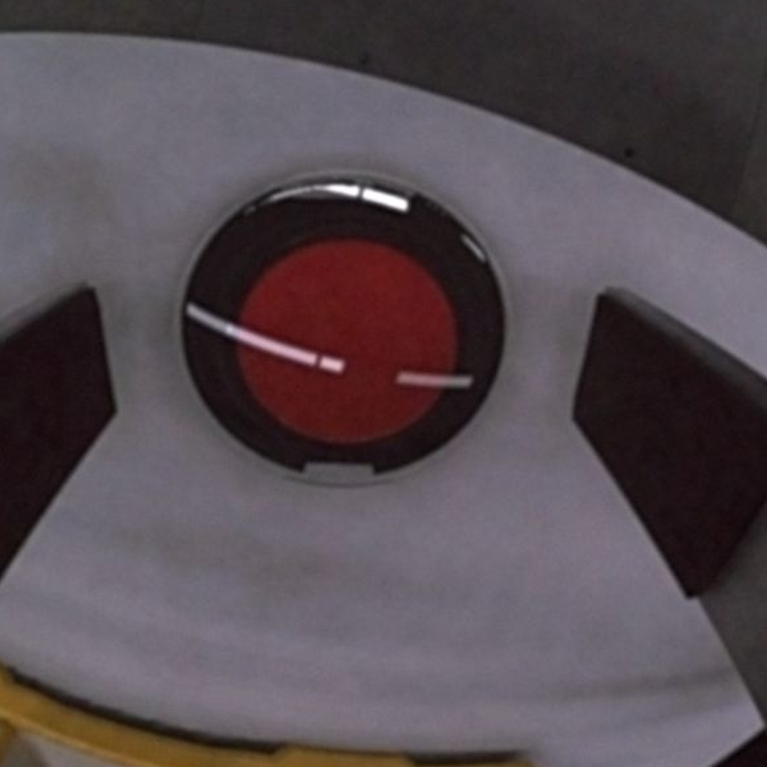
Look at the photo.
Q: My camera shows point (299, 117); should I move up or down in this frame to point straight at it?
A: up
Q: Test item: indicate whether point (133, 218) is located left or right of the gripper.
A: left
Q: Distance of point (628, 141) from the gripper fingertips (metres)? Round it.
A: 0.43
Q: Please tell me how far I should go up or down in the gripper's frame to center on point (133, 218). (in metres) Round it.
A: up by 0.02
